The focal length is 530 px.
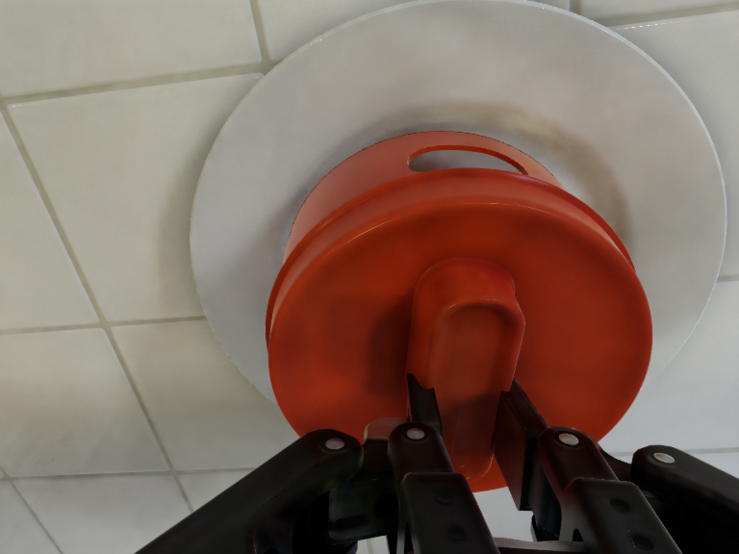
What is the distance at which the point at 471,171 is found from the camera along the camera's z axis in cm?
14.6

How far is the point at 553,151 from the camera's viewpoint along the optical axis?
7.93 inches

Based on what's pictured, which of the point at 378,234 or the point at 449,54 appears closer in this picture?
the point at 378,234

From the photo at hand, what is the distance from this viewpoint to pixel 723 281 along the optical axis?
0.779ft

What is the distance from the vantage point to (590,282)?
15.2cm

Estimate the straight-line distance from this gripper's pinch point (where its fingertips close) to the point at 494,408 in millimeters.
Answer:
13

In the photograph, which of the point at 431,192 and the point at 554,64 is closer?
the point at 431,192

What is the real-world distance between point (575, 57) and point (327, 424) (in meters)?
0.147

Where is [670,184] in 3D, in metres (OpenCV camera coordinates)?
(0.110, -0.034, 0.194)

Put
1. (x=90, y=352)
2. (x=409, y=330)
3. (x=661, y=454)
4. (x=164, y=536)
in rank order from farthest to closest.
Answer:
(x=90, y=352), (x=409, y=330), (x=661, y=454), (x=164, y=536)

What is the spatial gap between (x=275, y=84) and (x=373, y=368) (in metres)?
0.101

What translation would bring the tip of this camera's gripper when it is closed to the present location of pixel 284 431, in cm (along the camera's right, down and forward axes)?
(-7.6, 4.8, 13.6)

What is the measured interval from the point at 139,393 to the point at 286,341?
0.177 m

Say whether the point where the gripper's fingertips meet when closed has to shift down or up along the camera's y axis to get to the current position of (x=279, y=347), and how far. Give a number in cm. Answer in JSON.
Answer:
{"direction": "up", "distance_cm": 1.9}

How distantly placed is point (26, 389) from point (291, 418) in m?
0.208

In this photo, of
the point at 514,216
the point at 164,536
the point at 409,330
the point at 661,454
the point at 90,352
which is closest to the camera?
the point at 164,536

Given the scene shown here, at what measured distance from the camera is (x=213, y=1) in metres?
0.190

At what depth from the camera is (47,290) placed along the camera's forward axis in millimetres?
261

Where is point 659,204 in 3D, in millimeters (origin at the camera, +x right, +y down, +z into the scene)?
(109, -27, 199)

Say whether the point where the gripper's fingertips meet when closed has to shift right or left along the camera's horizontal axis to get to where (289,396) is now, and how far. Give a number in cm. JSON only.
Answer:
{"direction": "left", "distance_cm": 5.3}

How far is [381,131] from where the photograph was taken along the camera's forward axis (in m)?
0.199

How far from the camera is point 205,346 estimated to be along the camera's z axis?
27.4 centimetres

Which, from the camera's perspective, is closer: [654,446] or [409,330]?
[654,446]

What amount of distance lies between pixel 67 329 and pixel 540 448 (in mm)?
248

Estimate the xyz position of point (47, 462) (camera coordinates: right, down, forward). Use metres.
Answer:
(-0.199, 0.115, 0.329)

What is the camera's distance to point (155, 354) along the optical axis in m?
0.278

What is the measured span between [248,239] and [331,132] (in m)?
0.057
